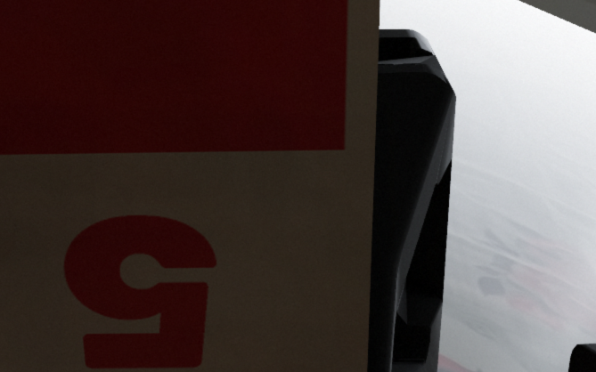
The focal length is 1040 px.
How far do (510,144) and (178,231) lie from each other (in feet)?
2.261

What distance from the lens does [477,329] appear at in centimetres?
47.0

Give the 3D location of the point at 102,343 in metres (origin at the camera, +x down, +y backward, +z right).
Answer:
(0.019, -0.124, -0.024)

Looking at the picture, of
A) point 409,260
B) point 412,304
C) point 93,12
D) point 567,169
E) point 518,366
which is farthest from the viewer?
point 567,169

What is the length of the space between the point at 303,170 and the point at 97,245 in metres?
0.025

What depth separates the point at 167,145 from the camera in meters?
0.113

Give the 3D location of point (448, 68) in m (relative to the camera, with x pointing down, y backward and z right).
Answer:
(-0.106, -0.938, 0.135)

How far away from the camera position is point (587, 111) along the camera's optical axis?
1016 millimetres

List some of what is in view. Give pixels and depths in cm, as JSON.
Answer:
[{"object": "card", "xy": [221, 145], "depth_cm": 11.4}]

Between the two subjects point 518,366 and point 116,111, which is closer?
point 116,111

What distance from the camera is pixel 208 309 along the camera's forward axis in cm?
12.3

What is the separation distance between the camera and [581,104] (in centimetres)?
103.5

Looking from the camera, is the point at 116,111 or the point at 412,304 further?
the point at 412,304

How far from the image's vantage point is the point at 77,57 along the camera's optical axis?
4.28 inches

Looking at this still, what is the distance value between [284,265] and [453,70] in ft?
2.745

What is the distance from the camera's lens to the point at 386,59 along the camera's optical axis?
0.210 meters

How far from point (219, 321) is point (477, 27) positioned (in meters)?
1.116

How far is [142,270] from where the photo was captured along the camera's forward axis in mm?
120
